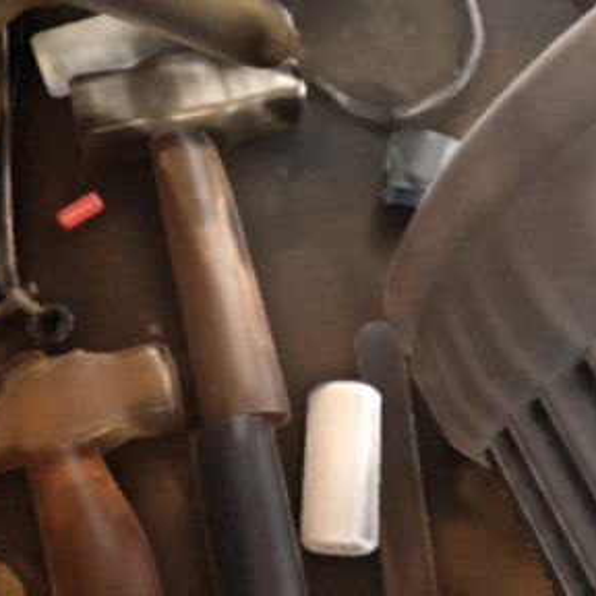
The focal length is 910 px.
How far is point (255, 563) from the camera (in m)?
0.266
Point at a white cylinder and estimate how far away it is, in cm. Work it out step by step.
Pixel: (346, 410)
Edge pixels: (338, 554), (343, 381)
Apparent size = sqrt((343 - 338)**2 + (554 - 381)**2) = 173 px
Actual size ~ 5.4 cm
Distance = focal length * actual size / apparent size = 910 * 5.4 / 173 = 28.4 cm
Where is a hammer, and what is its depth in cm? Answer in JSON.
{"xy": [108, 408], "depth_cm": 28.8}
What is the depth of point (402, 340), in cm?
23.5
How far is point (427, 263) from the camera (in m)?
0.196
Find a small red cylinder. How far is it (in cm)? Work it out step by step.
Pixel: (67, 214)
Edge pixels: (60, 223), (99, 199)
Apparent size = sqrt((99 - 60)**2 + (223 - 199)**2) = 46 px
Actual size ~ 1.7 cm
Distance = focal length * actual size / apparent size = 910 * 1.7 / 46 = 33.6 cm
